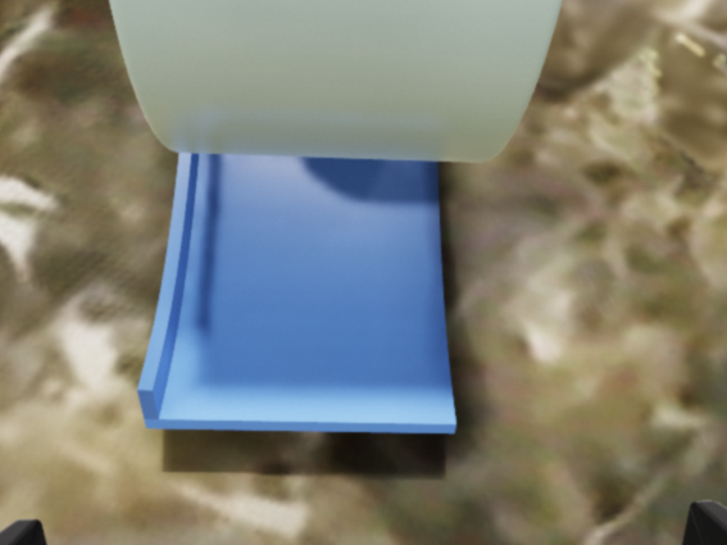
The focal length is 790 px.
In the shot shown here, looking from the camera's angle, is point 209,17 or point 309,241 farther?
point 309,241

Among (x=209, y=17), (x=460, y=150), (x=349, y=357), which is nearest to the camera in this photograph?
(x=209, y=17)

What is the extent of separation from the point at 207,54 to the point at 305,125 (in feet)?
0.057

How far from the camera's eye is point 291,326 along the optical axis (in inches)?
5.84

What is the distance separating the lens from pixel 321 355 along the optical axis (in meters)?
0.145

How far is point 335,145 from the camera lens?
0.107 metres

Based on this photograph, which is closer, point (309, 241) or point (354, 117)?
point (354, 117)

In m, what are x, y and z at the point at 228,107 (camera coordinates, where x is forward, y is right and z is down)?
(0.096, -0.016, -0.020)

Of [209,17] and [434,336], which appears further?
[434,336]

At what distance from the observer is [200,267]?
0.154 metres

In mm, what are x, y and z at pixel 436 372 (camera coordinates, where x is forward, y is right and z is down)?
(143, 13, 18)

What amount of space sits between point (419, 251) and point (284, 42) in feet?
0.256

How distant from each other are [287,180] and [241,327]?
3.4cm

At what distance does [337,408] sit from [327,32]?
72 millimetres

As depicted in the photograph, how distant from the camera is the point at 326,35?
3.34 inches

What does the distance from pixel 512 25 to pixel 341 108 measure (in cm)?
2.3

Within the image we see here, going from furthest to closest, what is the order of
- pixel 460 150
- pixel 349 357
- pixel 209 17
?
pixel 349 357 > pixel 460 150 > pixel 209 17

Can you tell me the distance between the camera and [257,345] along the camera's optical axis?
0.145m

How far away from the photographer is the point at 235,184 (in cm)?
16.2

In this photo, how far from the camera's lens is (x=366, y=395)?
0.456 feet

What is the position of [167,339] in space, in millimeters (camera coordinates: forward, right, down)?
(138, -34, 12)

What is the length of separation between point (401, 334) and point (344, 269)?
0.018 m

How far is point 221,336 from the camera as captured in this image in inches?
5.76
